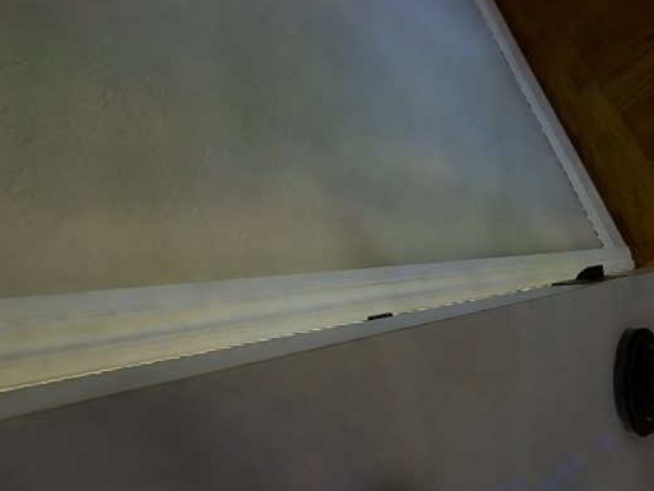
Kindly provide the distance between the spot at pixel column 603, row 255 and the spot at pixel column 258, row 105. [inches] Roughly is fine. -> 34 in
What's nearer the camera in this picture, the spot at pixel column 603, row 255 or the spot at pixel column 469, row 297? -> the spot at pixel column 469, row 297
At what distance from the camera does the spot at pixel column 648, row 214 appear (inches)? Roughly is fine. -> 30 in
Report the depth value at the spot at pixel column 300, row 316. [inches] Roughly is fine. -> 14 in
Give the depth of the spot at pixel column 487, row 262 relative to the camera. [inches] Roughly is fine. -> 20 in
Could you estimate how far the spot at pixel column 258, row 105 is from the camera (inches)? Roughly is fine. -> 19 in
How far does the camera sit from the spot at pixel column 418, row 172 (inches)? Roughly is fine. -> 22 in
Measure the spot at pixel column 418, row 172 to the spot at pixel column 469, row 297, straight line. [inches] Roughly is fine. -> 10 in
